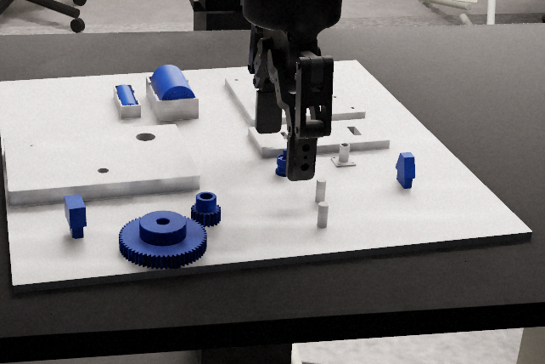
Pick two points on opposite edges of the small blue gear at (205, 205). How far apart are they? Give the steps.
True span ≈ 2.6 cm
Edges: (205, 191), (205, 226)
Span in the image = 226 − 191 = 35 px
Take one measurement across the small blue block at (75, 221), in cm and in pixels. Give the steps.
True span ≈ 3.2 cm
Edges: (73, 194), (77, 238)
Span in the image = √((77 − 73)² + (238 − 194)²) = 44 px
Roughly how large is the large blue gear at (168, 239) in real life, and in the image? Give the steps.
True span ≈ 6.2 cm
Edges: (118, 239), (206, 239)
Span in the image = 206 − 118 = 88 px
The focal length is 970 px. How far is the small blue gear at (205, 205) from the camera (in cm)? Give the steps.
Distance from the camera = focal length × true span ÷ span in the image = 970 × 2.6 ÷ 35 = 72.1 cm
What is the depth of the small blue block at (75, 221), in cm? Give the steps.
Distance from the camera = focal length × true span ÷ span in the image = 970 × 3.2 ÷ 44 = 70.5 cm
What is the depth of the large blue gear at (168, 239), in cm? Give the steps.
Distance from the camera = focal length × true span ÷ span in the image = 970 × 6.2 ÷ 88 = 68.3 cm
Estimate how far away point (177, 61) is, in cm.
106.2
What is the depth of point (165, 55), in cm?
107.9
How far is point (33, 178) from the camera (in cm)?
76.2
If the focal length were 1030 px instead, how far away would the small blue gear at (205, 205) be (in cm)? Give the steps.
Distance from the camera = focal length × true span ÷ span in the image = 1030 × 2.6 ÷ 35 = 76.5 cm
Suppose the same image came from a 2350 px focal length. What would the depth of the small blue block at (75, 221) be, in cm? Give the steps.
Distance from the camera = focal length × true span ÷ span in the image = 2350 × 3.2 ÷ 44 = 170.9 cm
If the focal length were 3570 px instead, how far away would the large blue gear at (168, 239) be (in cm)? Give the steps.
Distance from the camera = focal length × true span ÷ span in the image = 3570 × 6.2 ÷ 88 = 251.5 cm
